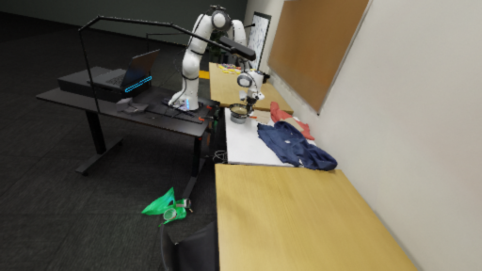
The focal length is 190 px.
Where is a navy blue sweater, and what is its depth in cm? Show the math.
Position in the image: (297, 155)
Edge pixels: (262, 124), (321, 170)
Size in the image = √((321 − 262)² + (170 − 124)²) = 75 px
Physical size ≈ 57.7 cm
Distance = focal length × physical size ÷ size in the image = 190 × 57.7 ÷ 75 = 146.2 cm
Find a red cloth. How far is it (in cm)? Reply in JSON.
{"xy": [274, 115], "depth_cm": 181.1}
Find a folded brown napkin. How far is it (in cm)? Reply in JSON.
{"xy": [265, 116], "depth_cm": 185.2}
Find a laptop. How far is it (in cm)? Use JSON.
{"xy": [117, 78], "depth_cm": 141.9}
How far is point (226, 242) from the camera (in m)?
0.807
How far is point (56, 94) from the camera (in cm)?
132.8
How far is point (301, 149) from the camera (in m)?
1.388
